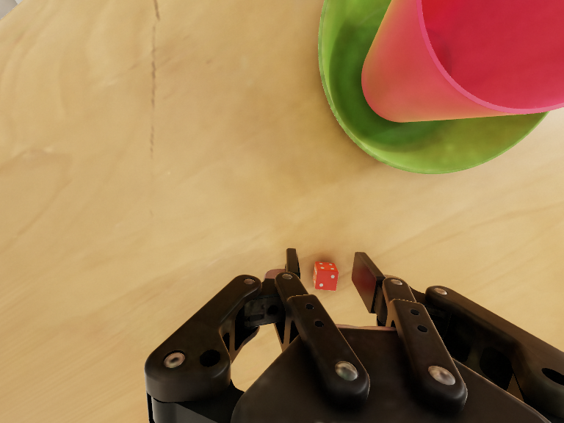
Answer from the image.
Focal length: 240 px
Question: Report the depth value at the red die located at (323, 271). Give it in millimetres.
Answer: ~168 millimetres.

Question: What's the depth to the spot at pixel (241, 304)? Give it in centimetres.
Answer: ~9.9 centimetres.

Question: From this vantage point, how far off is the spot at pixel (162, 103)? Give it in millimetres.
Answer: ~161 millimetres.

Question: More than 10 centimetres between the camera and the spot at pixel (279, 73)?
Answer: Yes.

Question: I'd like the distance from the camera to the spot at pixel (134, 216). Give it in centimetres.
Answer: ~17.8 centimetres.

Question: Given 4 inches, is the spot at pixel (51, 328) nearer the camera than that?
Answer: No.

